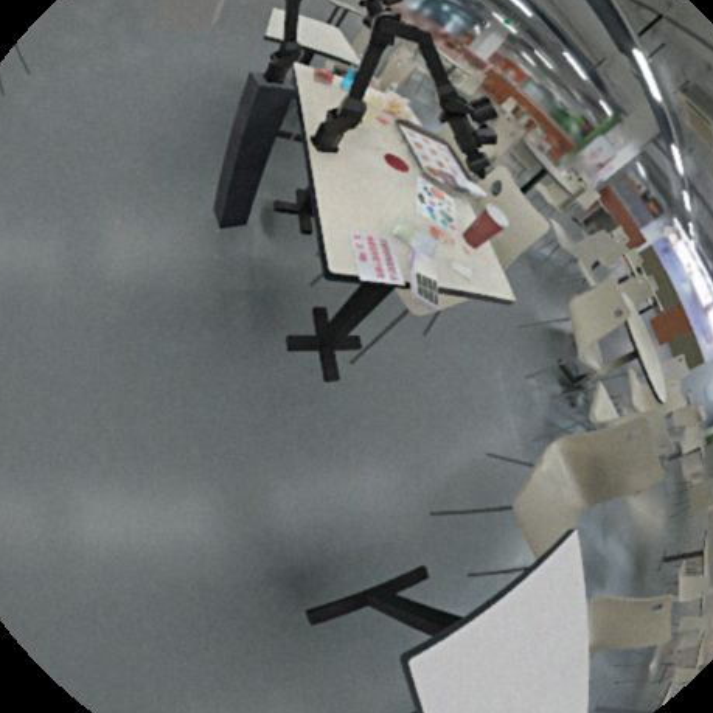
| spatial distance the red paper cup at pixel 482,226 to the dark tray at pixel 406,121 (millimetres) | 660 |
| measured distance the chair at pixel 580,471 to the illustrated white sheet at pixel 435,199 (millimetres) | 1307 |
| sensor-to-chair at pixel 580,471 distance (millimetres) | 1151 |
| the spot at pixel 497,199 depth from viewpoint (millimetres) | 1121 |
